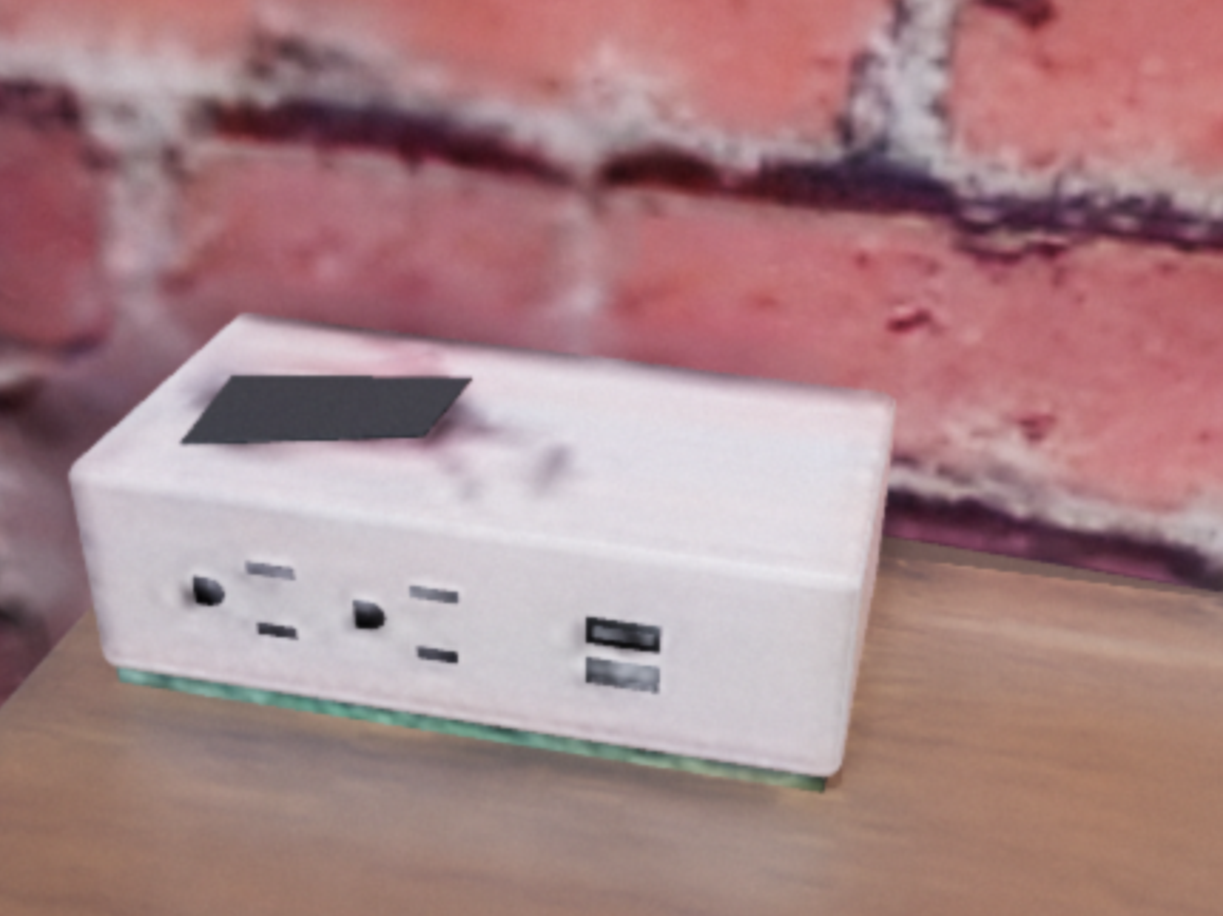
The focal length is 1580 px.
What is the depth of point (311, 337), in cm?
32.1
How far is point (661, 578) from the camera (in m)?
0.262
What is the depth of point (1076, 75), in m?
0.294
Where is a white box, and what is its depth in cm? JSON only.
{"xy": [288, 539], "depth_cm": 27.2}
